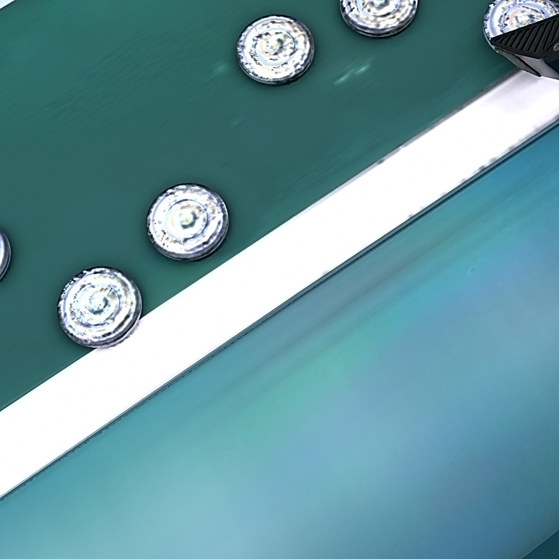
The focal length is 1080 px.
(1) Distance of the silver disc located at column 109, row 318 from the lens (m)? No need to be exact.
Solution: 0.60 m
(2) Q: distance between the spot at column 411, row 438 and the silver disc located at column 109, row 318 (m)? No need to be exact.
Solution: 0.18 m
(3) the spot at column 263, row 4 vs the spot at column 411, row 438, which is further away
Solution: the spot at column 263, row 4
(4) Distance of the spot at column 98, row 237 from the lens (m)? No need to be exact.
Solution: 0.63 m
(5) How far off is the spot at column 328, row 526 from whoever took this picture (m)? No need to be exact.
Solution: 0.56 m
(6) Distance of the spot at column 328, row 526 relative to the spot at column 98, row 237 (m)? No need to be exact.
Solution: 0.21 m
